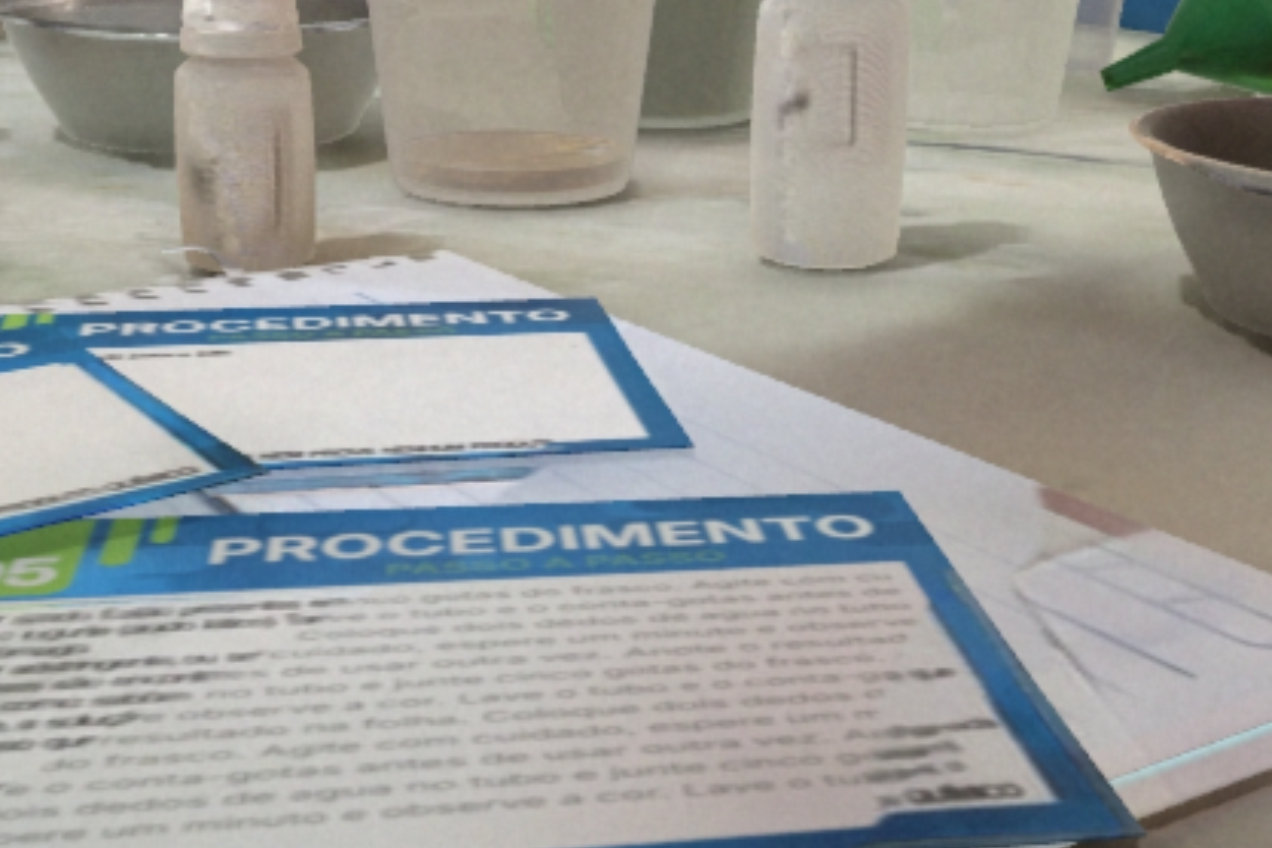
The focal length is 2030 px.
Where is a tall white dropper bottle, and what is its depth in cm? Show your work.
Pixel: (822, 105)
Edges: (753, 107), (908, 111)
Apparent size = sqrt((908 - 753)^2 + (111 - 107)^2) = 155 px
True size: about 2.6 cm
Distance from the camera = focal length * true size / apparent size = 2030 * 2.6 / 155 = 34.1 cm
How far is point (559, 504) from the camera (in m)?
0.219
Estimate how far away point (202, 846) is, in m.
0.148
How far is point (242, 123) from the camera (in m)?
0.320
